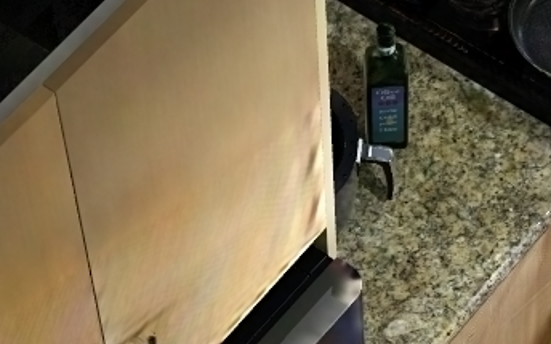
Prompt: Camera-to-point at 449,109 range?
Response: Roughly 4.59 meters.

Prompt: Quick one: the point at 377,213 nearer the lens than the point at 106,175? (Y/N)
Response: N.

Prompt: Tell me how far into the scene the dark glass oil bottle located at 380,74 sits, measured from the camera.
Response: Roughly 4.37 meters.

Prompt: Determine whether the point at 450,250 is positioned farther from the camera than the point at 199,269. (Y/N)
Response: Y.

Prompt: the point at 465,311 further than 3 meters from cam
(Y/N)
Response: Y.

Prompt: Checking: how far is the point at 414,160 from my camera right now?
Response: Roughly 4.54 meters.

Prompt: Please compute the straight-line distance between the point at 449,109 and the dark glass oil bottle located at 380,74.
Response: Roughly 0.27 meters.

